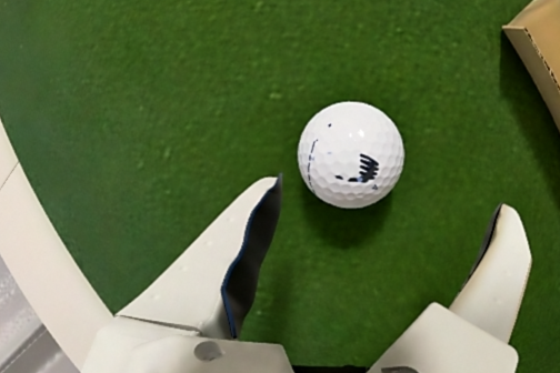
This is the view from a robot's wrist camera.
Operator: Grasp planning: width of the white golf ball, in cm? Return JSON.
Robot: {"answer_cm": 4.1}
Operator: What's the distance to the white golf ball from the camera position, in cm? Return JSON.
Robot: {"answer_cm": 12.3}
